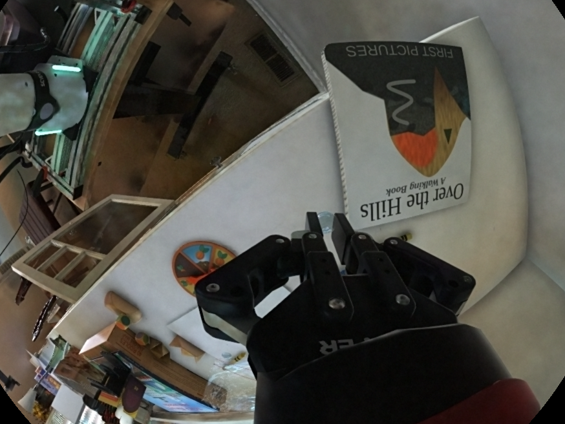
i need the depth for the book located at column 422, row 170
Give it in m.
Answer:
The depth is 0.205 m.
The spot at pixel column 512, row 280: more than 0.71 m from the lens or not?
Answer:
Nope
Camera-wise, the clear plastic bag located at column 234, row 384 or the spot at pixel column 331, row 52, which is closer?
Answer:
The spot at pixel column 331, row 52 is nearer.
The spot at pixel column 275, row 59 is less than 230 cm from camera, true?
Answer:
Yep
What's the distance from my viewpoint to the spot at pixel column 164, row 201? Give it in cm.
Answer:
It's about 124.3 cm away.
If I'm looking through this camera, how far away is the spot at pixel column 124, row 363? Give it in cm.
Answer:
29.3 cm.
